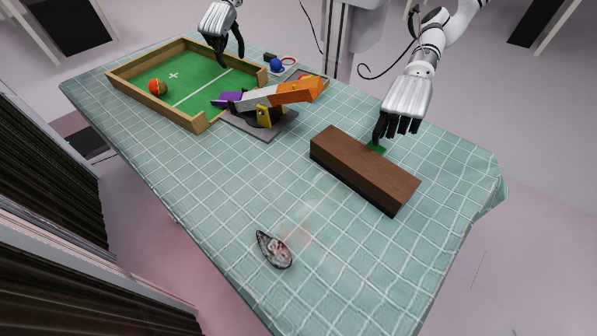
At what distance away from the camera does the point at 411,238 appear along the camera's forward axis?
0.467 metres

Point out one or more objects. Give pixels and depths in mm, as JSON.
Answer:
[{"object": "white rectangular plate", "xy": [285, 67], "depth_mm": 840}, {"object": "long angled board", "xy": [310, 89], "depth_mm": 498}, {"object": "court", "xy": [190, 99], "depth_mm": 735}, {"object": "case", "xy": [346, 166], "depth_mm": 500}]

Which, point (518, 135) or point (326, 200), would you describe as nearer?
point (326, 200)

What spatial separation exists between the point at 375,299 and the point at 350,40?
82.2 cm

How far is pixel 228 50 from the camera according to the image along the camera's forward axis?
3.043 feet

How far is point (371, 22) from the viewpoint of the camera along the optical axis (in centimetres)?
81.9

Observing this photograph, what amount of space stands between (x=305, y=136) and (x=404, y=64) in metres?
2.007

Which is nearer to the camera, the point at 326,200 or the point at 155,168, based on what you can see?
the point at 326,200

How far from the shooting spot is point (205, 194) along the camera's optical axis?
0.532 m

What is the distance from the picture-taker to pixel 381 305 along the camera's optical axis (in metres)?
0.398

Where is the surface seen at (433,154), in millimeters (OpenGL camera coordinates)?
(331, 33, -596)

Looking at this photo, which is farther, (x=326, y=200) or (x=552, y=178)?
(x=552, y=178)

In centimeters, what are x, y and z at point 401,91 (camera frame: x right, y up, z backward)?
(19.4, 14.4, -45.6)

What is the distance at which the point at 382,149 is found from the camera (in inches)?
20.63

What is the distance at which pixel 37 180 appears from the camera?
94.3cm

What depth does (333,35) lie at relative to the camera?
2.835 feet

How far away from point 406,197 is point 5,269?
2.054ft

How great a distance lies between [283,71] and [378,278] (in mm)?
681
